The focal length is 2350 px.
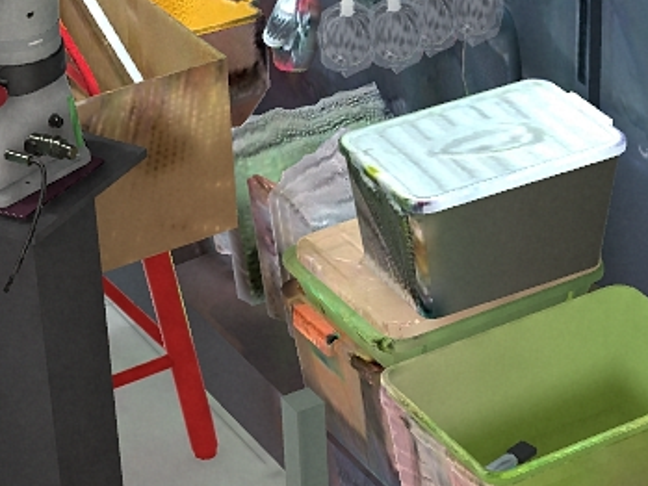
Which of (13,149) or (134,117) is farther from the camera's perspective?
(134,117)

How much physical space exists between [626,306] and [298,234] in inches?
20.08

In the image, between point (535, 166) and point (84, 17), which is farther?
point (84, 17)

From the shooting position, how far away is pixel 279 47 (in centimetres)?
336.5

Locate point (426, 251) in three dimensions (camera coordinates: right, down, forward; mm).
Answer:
(133, 11, 3064)

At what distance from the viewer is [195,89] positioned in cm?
319.8

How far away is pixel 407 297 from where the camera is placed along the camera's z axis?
316.0cm

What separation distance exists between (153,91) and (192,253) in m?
0.732

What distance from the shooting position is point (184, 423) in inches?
142.40

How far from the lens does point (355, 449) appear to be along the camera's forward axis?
11.066 feet

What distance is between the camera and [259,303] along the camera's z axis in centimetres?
374.3

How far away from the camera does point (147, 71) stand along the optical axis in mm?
3448

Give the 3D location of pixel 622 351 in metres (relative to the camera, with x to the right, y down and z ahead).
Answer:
(0.419, 0.152, 3.315)

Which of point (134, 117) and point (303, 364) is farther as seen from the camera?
point (303, 364)

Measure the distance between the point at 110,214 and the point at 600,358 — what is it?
0.717 meters

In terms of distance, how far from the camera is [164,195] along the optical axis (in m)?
3.248

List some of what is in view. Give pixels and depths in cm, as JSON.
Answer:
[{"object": "beige lid", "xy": [322, 253], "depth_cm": 328.9}, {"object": "dark storage box", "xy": [403, 255], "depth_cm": 311.1}]

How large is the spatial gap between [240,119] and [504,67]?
0.598 m
